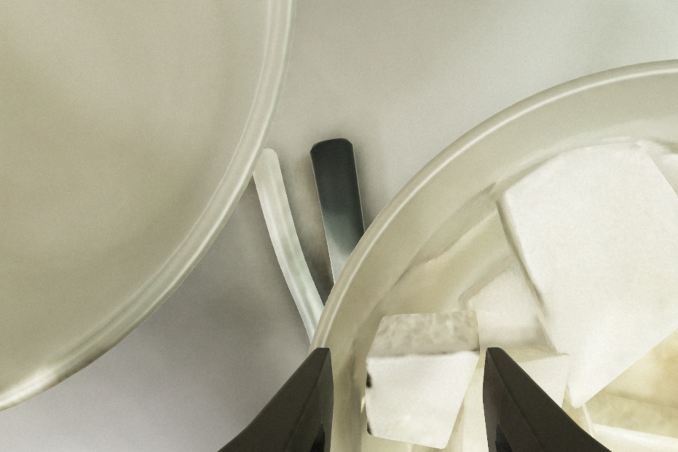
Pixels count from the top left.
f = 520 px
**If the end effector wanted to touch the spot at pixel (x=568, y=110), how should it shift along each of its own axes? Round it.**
3 centimetres to the right, 5 centimetres up and 3 centimetres forward

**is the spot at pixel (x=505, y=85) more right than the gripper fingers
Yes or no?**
yes

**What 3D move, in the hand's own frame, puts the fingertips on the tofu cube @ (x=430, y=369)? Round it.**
1 centimetre to the right, 1 centimetre down and 1 centimetre forward

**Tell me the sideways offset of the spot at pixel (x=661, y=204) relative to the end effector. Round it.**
7 centimetres to the right

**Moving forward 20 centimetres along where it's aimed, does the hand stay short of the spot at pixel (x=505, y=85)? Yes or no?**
no

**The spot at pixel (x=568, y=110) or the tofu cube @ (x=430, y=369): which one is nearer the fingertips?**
the tofu cube @ (x=430, y=369)

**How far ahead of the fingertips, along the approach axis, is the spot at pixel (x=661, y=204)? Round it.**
around 4 centimetres

